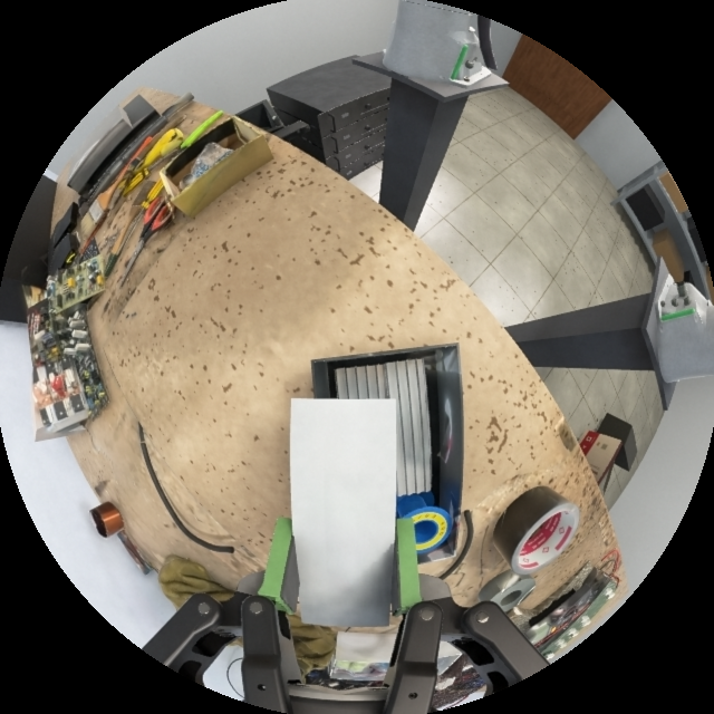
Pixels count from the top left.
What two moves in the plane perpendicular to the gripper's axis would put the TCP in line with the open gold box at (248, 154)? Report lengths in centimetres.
left by 11.1, up by 25.2
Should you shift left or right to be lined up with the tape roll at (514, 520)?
right
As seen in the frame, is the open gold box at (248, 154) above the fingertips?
yes
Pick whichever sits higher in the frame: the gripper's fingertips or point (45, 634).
the gripper's fingertips
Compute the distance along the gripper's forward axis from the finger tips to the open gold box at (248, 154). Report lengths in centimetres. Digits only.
18.2
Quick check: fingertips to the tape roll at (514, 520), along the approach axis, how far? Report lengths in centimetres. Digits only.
5.7
